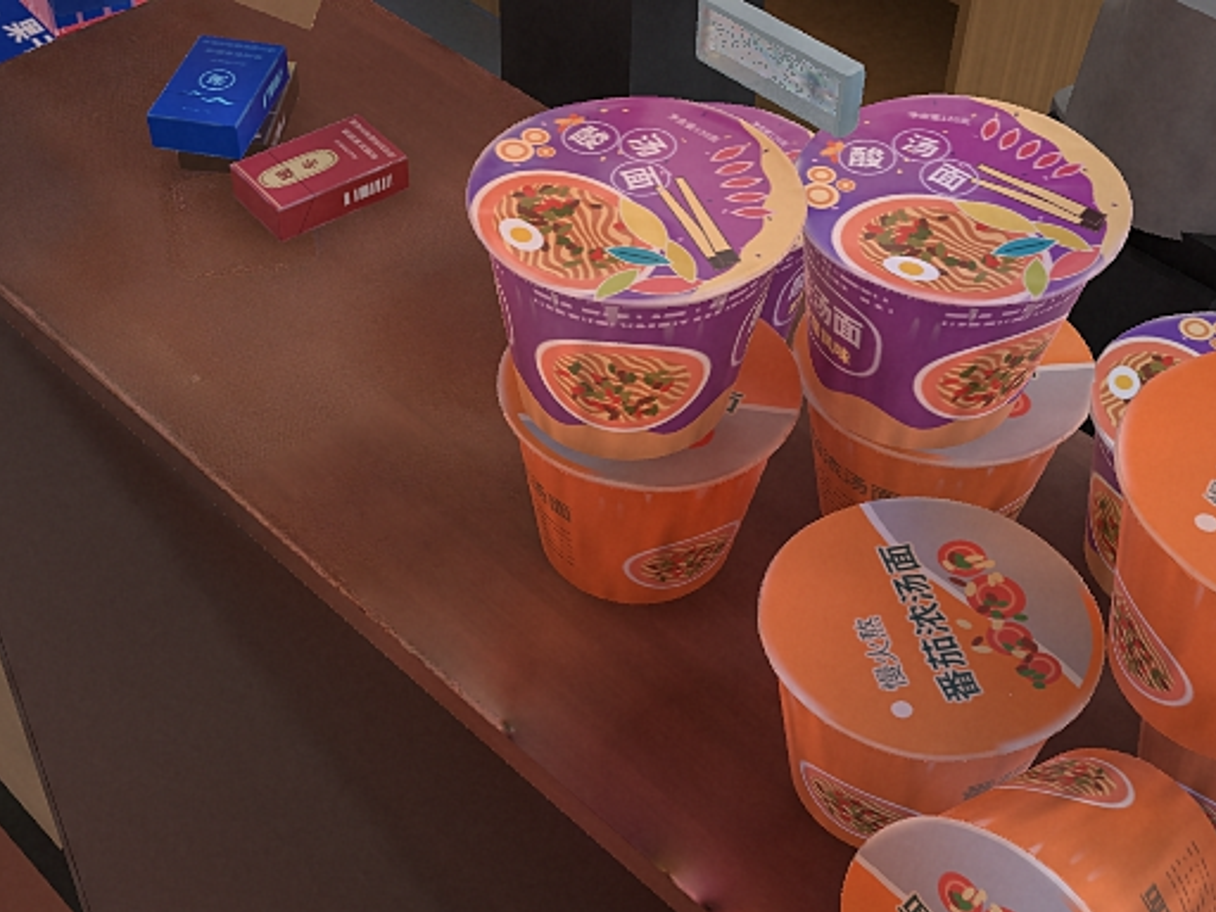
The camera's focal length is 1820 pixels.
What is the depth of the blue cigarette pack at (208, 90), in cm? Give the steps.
Real size: about 6.2 cm
Edges: (175, 70), (263, 123)
Size in pixels = sqrt((263 - 175)^2 + (123 - 70)^2) = 103 px
Depth = focal length * real size / size in pixels = 1820 * 6.2 / 103 = 109.6 cm
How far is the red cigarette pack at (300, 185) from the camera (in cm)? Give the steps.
Real size: about 9.4 cm
Edges: (247, 206), (396, 147)
Size in pixels = sqrt((396 - 247)^2 + (206 - 147)^2) = 160 px
Depth = focal length * real size / size in pixels = 1820 * 9.4 / 160 = 106.9 cm
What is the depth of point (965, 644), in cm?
71.1
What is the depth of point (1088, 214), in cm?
72.0
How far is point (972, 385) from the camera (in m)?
0.742
